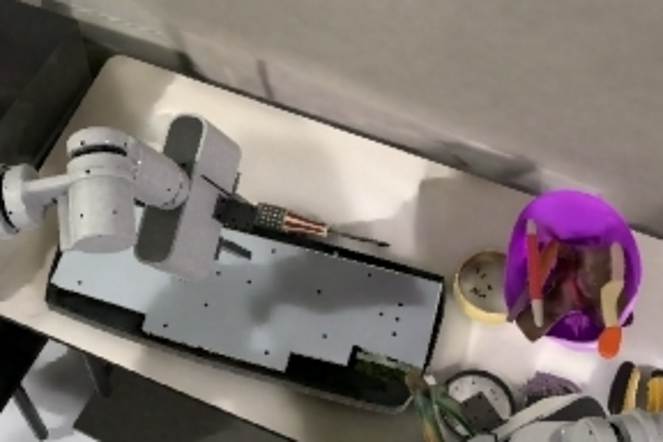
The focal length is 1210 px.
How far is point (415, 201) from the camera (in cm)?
149.1
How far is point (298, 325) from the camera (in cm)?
140.0
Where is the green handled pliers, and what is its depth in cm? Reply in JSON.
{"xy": [422, 404], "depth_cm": 129.6}
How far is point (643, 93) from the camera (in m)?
1.27
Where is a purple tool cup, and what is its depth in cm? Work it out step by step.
Location: (549, 242)
Edges: (506, 256), (639, 284)
Span in the image = sqrt((639 - 506)**2 + (284 - 256)**2) = 136 px
True span ~ 14.9 cm
Distance = focal length * true span / span in the image = 1210 * 14.9 / 136 = 132.6 cm
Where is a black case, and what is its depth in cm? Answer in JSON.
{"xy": [387, 374], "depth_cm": 137.1}
